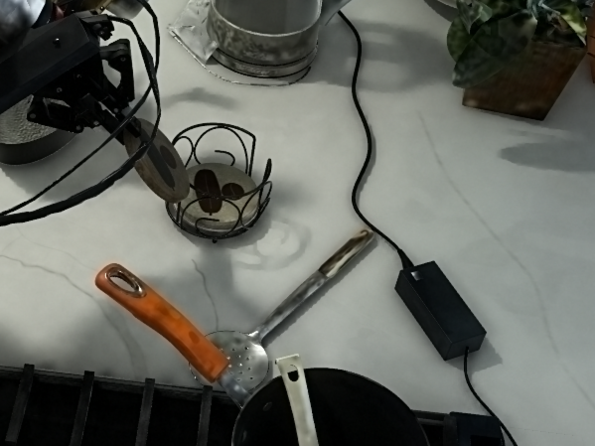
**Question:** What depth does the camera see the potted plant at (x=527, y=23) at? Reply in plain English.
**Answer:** The potted plant at (x=527, y=23) has a depth from the camera of 1.38 m.

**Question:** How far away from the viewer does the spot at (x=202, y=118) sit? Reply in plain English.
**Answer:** The distance from the camera to the spot at (x=202, y=118) comes out to 1.45 m.

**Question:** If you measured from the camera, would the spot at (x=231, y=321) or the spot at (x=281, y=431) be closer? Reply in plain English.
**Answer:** Of the spot at (x=231, y=321) and the spot at (x=281, y=431), the lower depth value goes to the spot at (x=281, y=431).

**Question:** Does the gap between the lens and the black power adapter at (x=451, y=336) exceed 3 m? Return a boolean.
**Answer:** false

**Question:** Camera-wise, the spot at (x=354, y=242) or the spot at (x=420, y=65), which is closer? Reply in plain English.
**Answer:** Looking at the spot at (x=354, y=242) and the spot at (x=420, y=65), the camera sits closer to the spot at (x=354, y=242).

